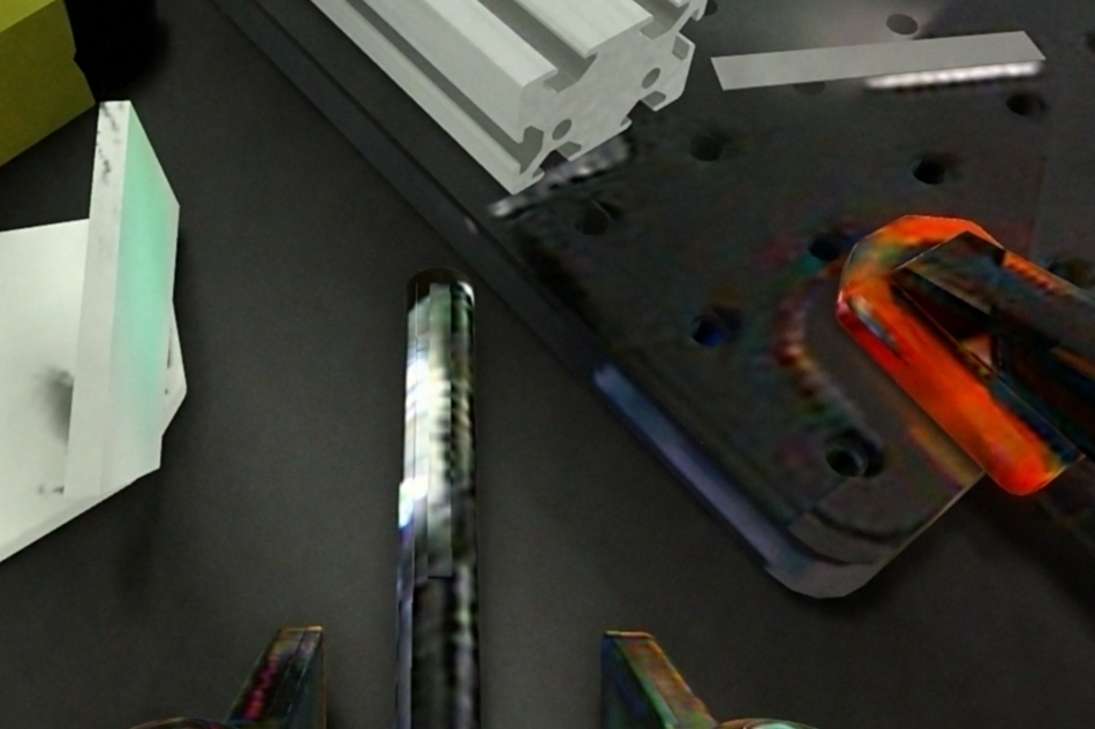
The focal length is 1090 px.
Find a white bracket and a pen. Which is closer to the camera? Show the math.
White bracket: at (61, 389), depth ≈ 16.1 cm
Pen: at (432, 560), depth ≈ 13.8 cm
Depths: 13.8 < 16.1
Closer: pen
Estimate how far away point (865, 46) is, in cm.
19.4
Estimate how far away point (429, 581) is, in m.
0.14
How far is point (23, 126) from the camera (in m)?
0.19
